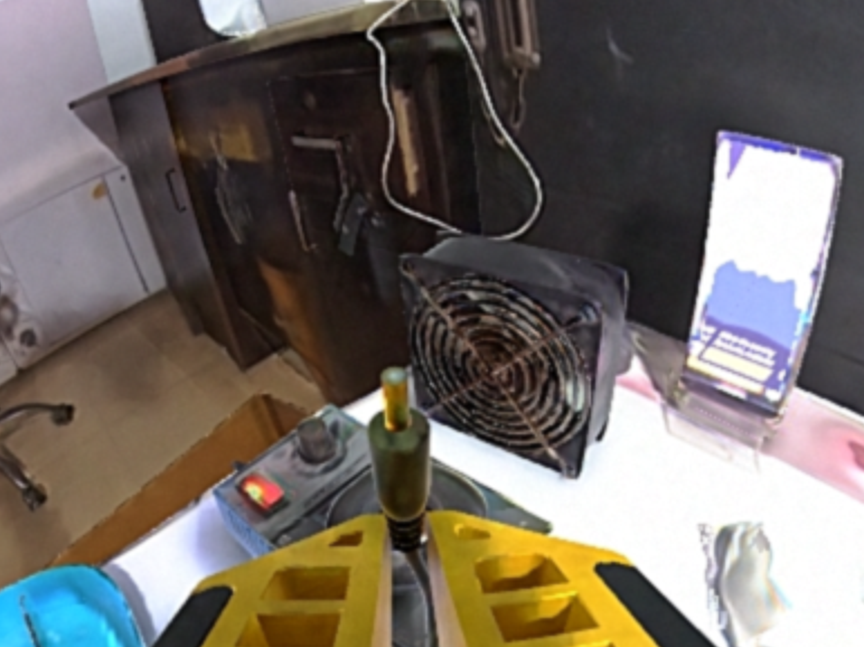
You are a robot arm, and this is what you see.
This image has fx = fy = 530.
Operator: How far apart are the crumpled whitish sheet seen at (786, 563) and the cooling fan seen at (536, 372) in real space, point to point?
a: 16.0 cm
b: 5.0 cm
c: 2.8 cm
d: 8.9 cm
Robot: a
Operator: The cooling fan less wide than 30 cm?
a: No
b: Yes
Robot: b
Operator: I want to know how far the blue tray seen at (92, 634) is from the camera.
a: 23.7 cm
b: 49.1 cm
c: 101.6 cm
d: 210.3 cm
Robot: a
